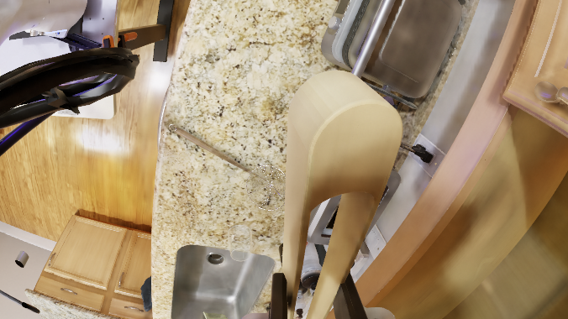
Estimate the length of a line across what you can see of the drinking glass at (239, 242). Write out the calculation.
Real span ≈ 11.9 cm
Opposite edges: (239, 224), (239, 261)
Apparent span = 261 − 224 = 37 px
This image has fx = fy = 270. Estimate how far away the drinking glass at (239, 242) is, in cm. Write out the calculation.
Depth = focal length × real span ÷ apparent span = 270 × 11.9 ÷ 37 = 86.8 cm
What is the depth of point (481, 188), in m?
0.238
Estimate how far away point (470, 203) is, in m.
0.248
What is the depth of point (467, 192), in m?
0.228
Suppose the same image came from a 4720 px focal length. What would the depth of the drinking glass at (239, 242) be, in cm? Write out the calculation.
Depth = focal length × real span ÷ apparent span = 4720 × 11.9 ÷ 37 = 1518.1 cm
